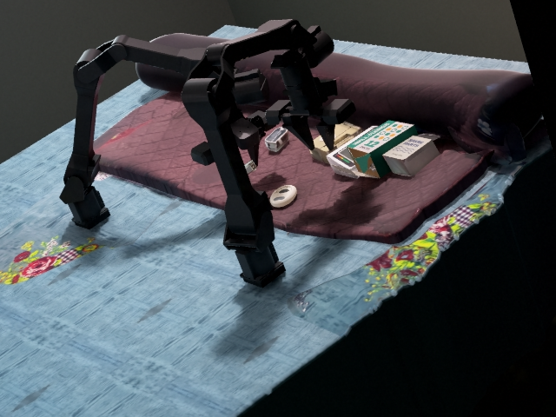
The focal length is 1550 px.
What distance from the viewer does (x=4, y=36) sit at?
4.955 metres

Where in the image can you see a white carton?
(414, 155)

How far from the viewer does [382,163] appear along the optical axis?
122.19 inches

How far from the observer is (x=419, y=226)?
2.918 m

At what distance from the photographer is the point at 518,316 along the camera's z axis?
2.990 meters

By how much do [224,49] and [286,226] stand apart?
458 mm

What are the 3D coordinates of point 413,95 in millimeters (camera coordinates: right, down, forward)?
(275, -228, 3146)

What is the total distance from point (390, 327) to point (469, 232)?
25.2 centimetres

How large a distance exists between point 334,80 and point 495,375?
65.4 centimetres

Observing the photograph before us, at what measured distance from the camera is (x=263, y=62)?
3.545 metres

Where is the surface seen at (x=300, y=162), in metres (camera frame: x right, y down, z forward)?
(0.048, -0.098, 3.334)

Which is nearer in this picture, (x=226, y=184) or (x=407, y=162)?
(x=226, y=184)

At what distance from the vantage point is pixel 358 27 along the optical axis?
4.971 meters

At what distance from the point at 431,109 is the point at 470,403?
0.593 m

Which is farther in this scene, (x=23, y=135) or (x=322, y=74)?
(x=23, y=135)

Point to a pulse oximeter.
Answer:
[272, 145]

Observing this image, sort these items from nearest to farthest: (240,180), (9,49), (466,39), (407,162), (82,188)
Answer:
(240,180), (407,162), (82,188), (466,39), (9,49)

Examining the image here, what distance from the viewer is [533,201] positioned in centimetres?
301.9

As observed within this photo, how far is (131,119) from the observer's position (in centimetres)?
379.4
